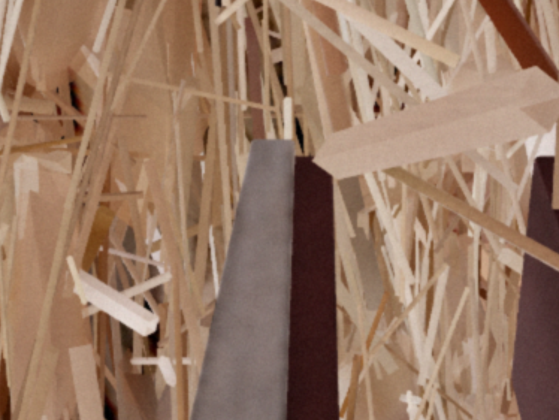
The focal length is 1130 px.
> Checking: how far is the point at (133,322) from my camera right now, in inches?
approximately 5.7 in
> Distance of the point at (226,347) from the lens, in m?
approximately 0.068 m
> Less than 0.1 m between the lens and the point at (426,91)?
yes
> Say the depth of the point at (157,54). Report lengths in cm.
approximately 13.9 cm
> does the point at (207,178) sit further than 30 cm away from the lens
no
